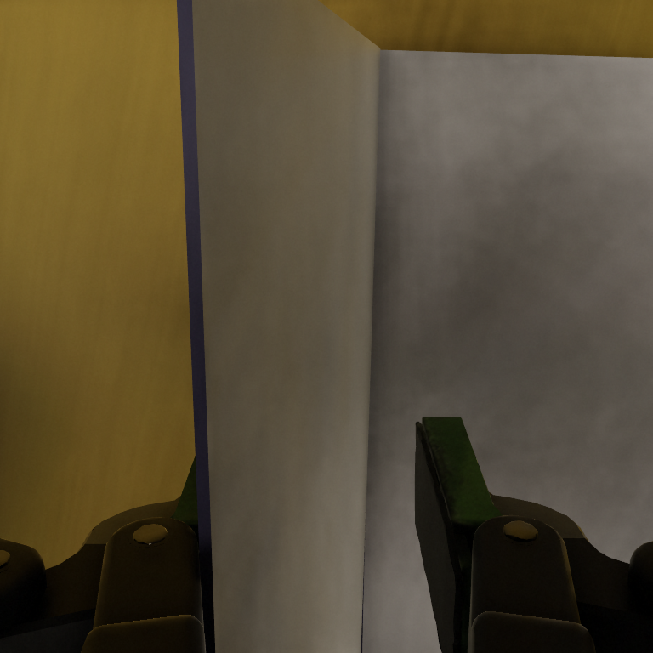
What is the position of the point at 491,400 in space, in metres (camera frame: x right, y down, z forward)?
(0.058, 0.026, 0.258)

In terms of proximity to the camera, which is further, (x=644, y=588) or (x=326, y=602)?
(x=326, y=602)

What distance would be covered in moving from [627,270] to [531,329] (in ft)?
0.13

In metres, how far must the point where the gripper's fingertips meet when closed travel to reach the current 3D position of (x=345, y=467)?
0.06

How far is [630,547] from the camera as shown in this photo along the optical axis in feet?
0.96

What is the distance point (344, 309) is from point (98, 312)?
10.6 cm

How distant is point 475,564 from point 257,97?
2.59 inches

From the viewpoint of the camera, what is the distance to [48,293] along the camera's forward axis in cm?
24.3

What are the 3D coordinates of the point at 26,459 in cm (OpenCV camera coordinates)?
(-10.4, 4.6, 25.6)

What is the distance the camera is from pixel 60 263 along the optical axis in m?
0.24

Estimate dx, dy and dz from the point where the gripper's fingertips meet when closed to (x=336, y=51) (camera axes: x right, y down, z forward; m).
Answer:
(0.001, -0.083, 0.006)

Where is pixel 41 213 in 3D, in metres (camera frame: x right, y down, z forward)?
(-0.091, -0.036, 0.236)

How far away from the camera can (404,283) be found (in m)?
0.24

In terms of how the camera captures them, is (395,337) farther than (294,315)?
Yes

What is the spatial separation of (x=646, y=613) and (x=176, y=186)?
196mm

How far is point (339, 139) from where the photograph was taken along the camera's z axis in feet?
0.52

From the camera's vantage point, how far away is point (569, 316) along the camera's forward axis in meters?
0.26

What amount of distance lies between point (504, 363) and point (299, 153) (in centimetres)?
15.4

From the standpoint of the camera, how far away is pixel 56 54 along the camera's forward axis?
0.737ft

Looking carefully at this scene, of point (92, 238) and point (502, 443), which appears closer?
point (92, 238)

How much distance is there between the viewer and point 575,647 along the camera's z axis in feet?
0.23

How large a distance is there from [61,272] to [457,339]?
0.436 ft

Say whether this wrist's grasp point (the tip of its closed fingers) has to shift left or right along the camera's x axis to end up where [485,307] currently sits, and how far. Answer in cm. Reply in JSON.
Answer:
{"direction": "right", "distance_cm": 5.2}

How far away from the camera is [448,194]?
0.765 ft

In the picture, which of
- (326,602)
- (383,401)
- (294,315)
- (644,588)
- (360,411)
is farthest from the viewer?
(383,401)

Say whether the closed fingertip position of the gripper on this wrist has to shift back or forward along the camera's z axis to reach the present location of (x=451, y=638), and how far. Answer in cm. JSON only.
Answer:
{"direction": "back", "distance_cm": 4.4}

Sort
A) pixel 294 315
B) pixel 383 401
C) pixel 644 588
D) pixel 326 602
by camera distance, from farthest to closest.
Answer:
pixel 383 401
pixel 326 602
pixel 294 315
pixel 644 588
